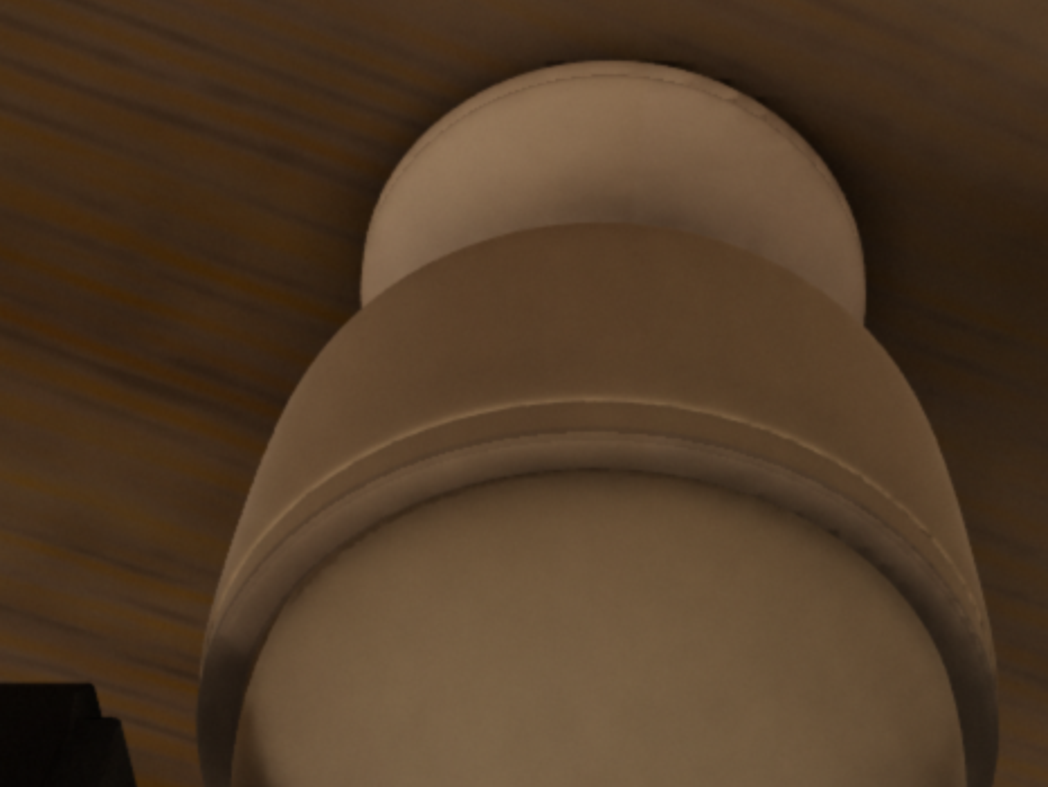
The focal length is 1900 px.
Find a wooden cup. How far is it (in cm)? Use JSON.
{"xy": [610, 205], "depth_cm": 14.2}
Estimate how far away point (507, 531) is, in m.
0.10
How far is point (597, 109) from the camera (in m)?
0.14
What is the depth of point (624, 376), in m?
0.10
